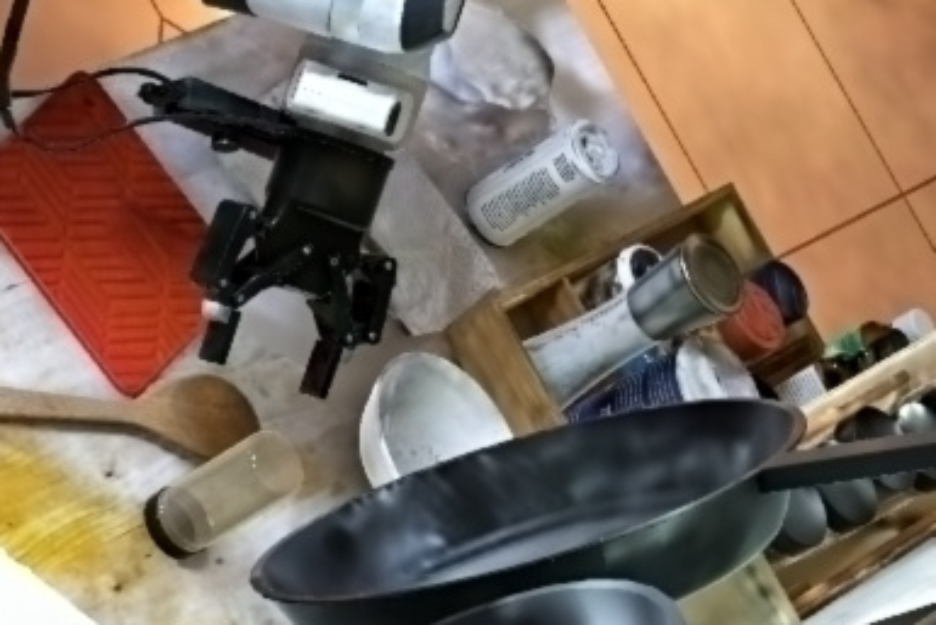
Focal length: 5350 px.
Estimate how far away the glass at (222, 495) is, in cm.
360.2
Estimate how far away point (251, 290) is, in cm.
346.5
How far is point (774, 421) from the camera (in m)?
2.54
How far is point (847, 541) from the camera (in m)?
3.03
